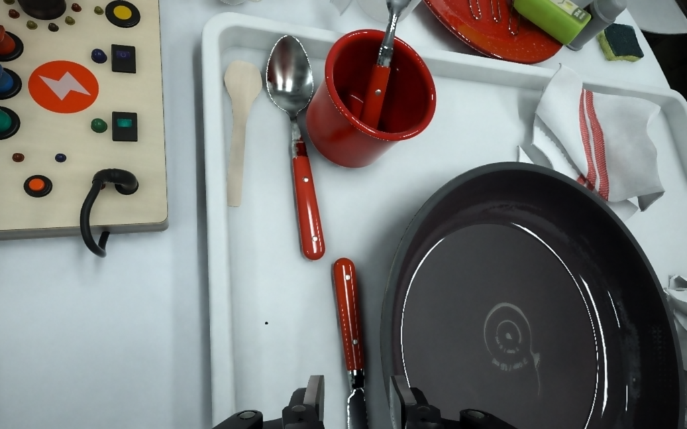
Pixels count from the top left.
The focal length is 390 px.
camera-to-pixel [142, 31] distance: 29.6 centimeters
camera distance difference the knife at [349, 287] vs pixel [85, 338]: 5.8 centimeters
the wooden spoon at [245, 81] z distance from camera: 33.9 centimeters
viewer distance to pixel [517, 30]: 49.6 centimeters
